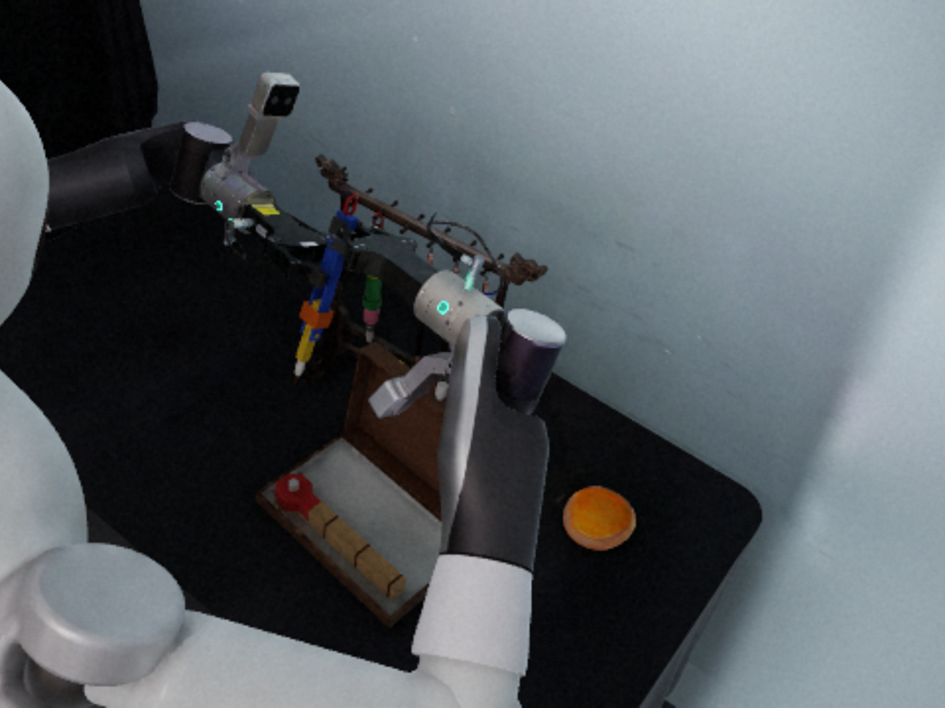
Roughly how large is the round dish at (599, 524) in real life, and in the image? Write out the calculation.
Physical size ≈ 9.6 cm
Opposite edges: (567, 503), (630, 534)
Apparent size = √((630 − 567)² + (534 − 503)²) = 70 px
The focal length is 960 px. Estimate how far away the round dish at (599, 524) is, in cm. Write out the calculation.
Depth = focal length × physical size / apparent size = 960 × 9.6 / 70 = 131.7 cm
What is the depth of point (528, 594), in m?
0.79
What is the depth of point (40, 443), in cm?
73.2
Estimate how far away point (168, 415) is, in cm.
140.3
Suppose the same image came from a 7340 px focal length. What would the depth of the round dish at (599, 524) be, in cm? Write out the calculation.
Depth = focal length × physical size / apparent size = 7340 × 9.6 / 70 = 1006.6 cm
